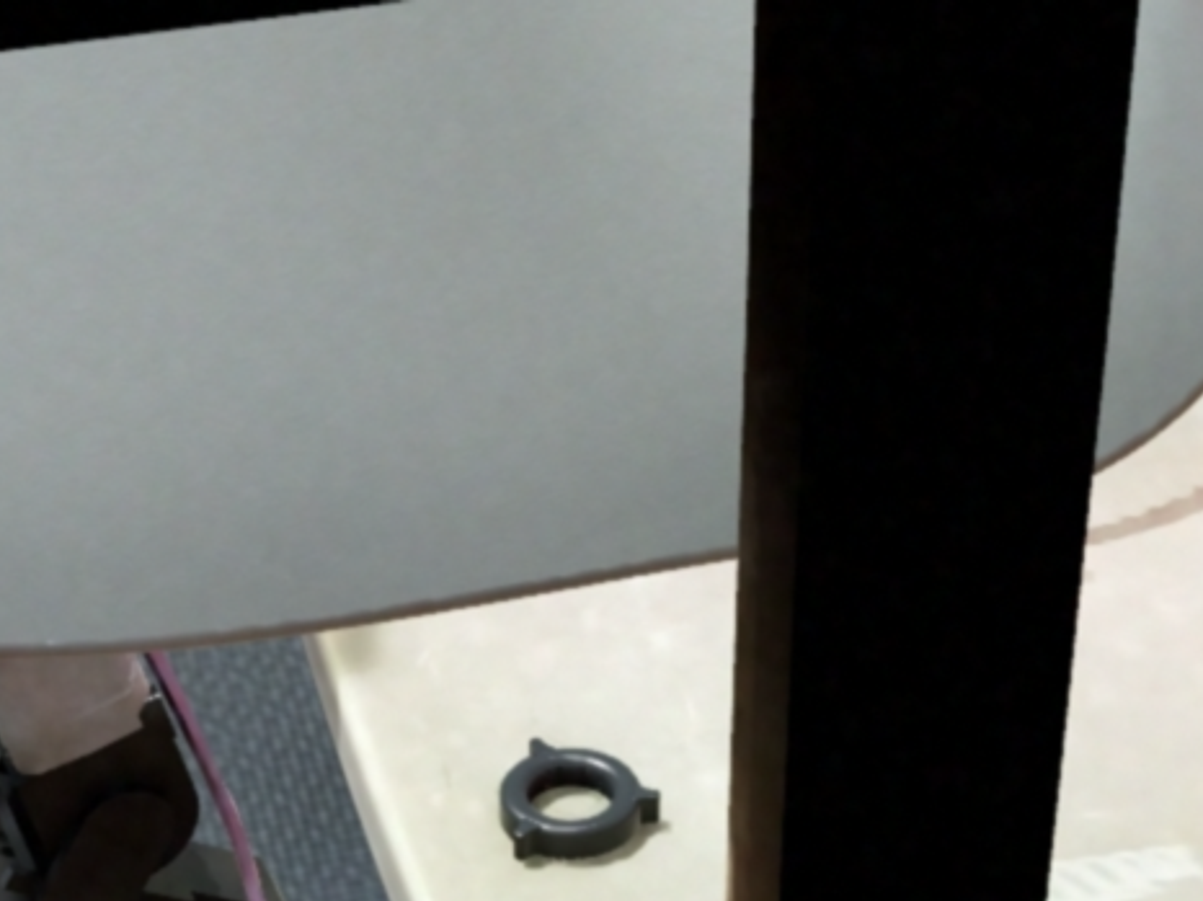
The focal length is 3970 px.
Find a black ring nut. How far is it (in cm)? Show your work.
Position in the image: (545, 760)
Opposite edges: (498, 800), (660, 800)
Apparent size = 660 − 498 = 162 px
Real size ≈ 6.1 cm
Distance from the camera = focal length × real size ÷ apparent size = 3970 × 6.1 ÷ 162 = 149.5 cm
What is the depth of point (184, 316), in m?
0.805
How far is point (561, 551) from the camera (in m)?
0.885
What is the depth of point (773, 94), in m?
0.769
